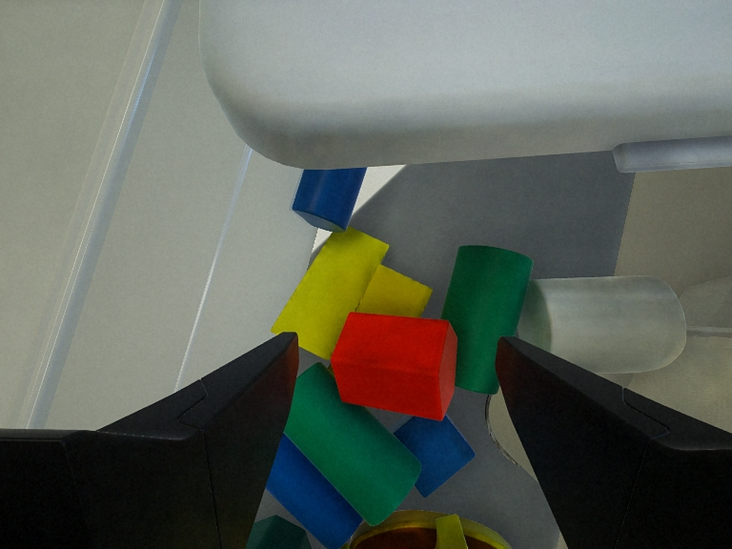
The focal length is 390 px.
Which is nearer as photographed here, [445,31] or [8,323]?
[445,31]

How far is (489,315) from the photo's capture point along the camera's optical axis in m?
0.16

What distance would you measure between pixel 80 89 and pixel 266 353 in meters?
0.23

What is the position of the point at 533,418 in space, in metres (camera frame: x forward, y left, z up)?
(0.087, -0.038, -0.033)

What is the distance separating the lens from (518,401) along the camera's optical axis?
0.305 ft

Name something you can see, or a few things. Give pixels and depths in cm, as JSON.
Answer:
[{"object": "red block", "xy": [398, 368], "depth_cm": 13.2}, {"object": "green block", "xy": [346, 433], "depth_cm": 14.8}]

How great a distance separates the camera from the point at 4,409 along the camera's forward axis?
203mm

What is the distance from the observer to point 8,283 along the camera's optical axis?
21.0 centimetres

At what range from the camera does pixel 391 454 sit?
149 millimetres

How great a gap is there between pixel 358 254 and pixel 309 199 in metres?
0.04

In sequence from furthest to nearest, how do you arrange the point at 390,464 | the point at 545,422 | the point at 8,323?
the point at 8,323 > the point at 390,464 > the point at 545,422

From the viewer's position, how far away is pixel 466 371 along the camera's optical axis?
156 millimetres

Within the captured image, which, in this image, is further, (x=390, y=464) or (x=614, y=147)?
(x=390, y=464)

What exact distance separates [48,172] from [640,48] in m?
0.27

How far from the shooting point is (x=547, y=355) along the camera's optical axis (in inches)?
3.55

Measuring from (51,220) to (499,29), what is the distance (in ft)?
0.81

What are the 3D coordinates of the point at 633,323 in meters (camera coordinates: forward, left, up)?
(0.145, -0.100, -0.018)

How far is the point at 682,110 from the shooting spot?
5.4 cm
